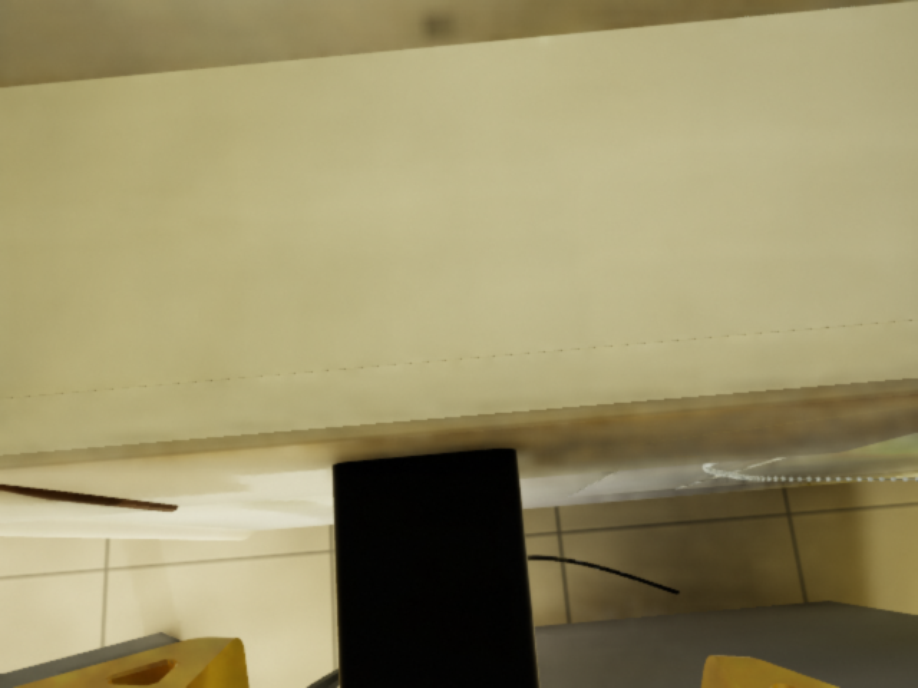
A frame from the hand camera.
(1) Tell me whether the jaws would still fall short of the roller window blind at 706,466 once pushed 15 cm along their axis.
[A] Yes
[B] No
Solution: A
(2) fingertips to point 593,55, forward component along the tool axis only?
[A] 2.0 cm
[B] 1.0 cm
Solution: A
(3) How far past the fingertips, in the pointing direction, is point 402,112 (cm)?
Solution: 1.6 cm.
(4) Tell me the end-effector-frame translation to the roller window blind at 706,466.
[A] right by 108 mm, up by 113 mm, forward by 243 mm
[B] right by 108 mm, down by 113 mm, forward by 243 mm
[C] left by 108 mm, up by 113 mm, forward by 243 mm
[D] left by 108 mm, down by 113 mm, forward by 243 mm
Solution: B
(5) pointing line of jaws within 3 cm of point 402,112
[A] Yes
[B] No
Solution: B
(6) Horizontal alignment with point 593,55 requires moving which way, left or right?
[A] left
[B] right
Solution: B
